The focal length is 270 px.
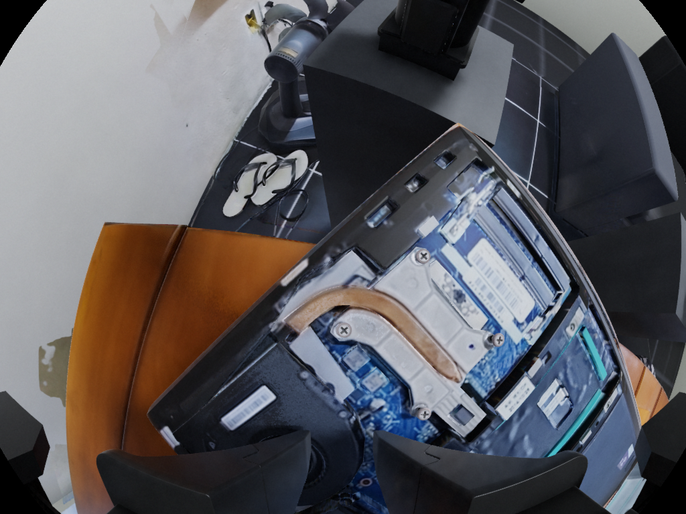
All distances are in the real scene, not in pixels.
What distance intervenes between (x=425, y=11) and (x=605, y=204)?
3.595 feet

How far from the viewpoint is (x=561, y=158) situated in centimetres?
93.3

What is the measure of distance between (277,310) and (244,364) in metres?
0.032

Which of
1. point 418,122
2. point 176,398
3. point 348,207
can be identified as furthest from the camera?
point 348,207

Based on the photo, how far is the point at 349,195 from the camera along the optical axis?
15.15 inches

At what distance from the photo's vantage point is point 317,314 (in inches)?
4.18

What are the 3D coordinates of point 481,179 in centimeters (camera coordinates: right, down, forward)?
(6.8, -3.9, 11.8)

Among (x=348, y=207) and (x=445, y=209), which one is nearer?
(x=445, y=209)

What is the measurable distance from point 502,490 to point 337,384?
8.7 cm

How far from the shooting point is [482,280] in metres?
0.116

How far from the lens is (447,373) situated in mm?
104

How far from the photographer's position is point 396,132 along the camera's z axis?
0.621ft

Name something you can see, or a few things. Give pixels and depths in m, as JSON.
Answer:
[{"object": "white flip flop", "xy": [248, 174], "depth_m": 0.963}]

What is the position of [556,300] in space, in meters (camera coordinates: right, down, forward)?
(0.115, 0.023, 0.112)

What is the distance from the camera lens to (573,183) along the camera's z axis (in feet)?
2.674

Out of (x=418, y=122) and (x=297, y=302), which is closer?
(x=297, y=302)

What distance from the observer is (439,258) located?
0.117 m

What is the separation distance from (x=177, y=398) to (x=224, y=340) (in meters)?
0.045
